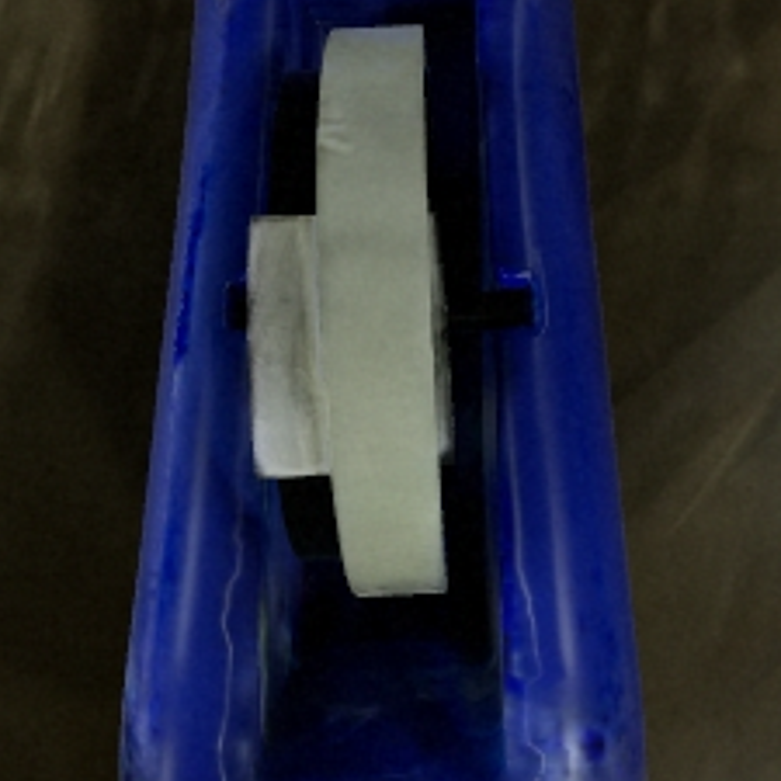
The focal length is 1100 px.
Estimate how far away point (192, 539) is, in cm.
14.6
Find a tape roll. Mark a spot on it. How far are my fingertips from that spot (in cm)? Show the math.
Where the fingertips would meet: pixel (420, 568), depth ≈ 8.7 cm
Tape roll: pixel (355, 279), depth ≈ 12.3 cm
Ahead = object depth - fingertip depth = 12.3 - 8.7 = 3.6 cm
Right of the fingertips ≈ -0.8 cm
Down from the fingertips ≈ -2.4 cm
Total distance = √(ahead² + right² + down²) = √(3.6² + (-0.8)² + (-2.4)²) = 4.4 cm
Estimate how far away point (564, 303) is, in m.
0.159
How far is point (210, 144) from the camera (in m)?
0.169
